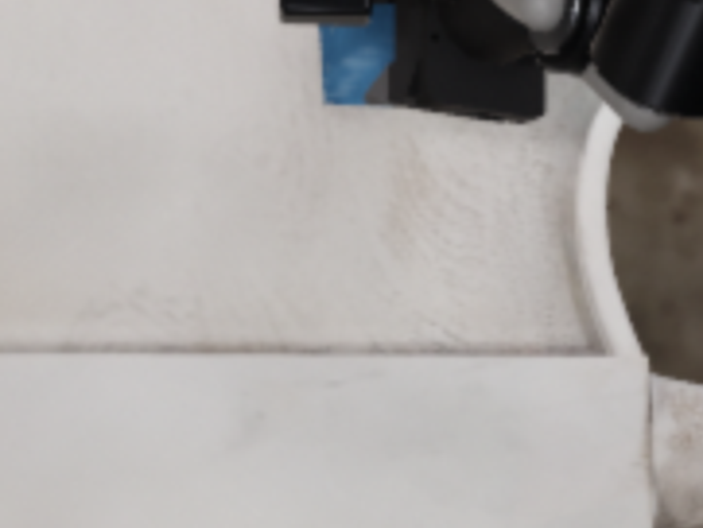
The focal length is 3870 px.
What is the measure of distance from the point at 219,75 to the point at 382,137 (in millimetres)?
85

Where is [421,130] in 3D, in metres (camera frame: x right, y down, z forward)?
(0.034, -0.065, 1.892)

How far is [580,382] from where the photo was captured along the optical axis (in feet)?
6.086

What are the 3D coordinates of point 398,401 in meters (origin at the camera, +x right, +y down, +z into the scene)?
(0.022, 0.066, 1.845)

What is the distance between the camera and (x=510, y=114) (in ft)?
5.907

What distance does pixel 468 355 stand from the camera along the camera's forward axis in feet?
6.137

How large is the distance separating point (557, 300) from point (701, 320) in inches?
34.91

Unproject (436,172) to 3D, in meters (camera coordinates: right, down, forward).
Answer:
(0.042, -0.044, 1.888)

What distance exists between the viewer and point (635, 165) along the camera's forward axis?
9.096 ft

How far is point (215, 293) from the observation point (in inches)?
73.45

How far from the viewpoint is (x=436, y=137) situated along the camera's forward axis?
1.892 metres

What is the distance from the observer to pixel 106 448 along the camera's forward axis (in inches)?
71.96

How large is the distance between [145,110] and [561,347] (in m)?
0.232

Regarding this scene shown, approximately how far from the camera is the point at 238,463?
1832 millimetres

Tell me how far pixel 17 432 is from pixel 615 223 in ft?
3.295

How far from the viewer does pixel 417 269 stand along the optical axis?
187.7 cm
